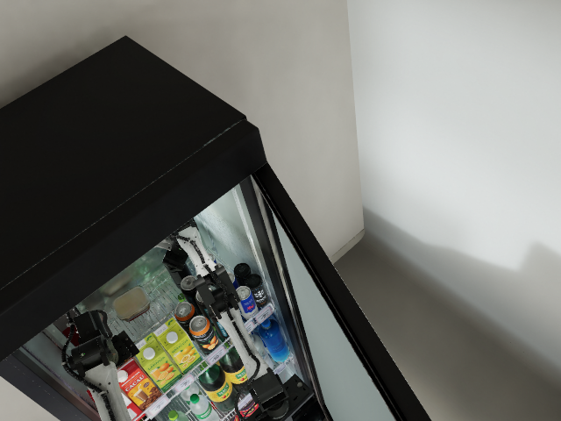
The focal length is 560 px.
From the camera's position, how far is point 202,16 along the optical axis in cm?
177.8

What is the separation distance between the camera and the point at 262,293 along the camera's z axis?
1793 millimetres

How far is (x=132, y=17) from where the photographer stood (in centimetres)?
162.1

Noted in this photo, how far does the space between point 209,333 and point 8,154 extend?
2.497 ft

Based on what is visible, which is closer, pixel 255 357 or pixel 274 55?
pixel 255 357

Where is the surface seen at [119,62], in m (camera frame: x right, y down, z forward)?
(-0.414, -0.380, 1.440)

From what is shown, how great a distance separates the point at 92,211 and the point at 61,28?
2.162 feet

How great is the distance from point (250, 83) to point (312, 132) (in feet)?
1.639

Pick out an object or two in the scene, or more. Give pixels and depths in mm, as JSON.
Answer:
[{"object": "glass fridge door", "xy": [356, 360], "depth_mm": 1131}, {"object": "green juice carton", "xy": [183, 360], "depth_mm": 1672}, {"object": "white price tag", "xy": [215, 354], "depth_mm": 1743}]

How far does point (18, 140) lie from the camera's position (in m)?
1.301

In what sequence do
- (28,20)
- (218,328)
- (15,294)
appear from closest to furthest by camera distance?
(15,294), (28,20), (218,328)

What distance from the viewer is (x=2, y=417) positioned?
6.948 feet

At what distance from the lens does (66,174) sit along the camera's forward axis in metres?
1.200

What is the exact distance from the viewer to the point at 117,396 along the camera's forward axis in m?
1.141

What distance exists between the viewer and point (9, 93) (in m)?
1.497

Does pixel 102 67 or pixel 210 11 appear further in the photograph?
pixel 210 11

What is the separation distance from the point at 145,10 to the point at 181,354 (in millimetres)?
1015

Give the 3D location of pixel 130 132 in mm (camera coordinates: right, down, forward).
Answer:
(-337, -174, 1253)
